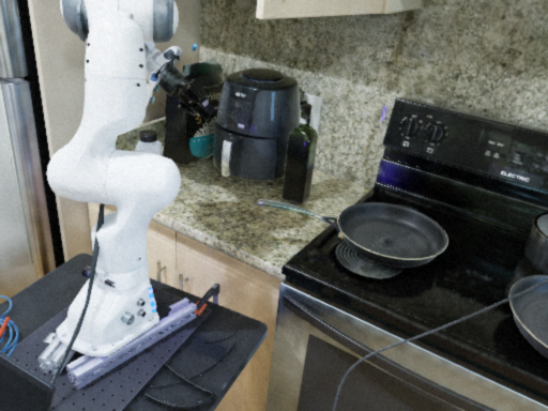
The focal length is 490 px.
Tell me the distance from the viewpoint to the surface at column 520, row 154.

approximately 1.30 m

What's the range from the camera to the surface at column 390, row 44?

approximately 1.47 m

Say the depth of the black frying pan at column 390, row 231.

approximately 1.29 m

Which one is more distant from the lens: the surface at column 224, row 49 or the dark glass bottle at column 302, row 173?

the surface at column 224, row 49

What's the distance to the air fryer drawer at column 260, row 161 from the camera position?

approximately 1.59 m

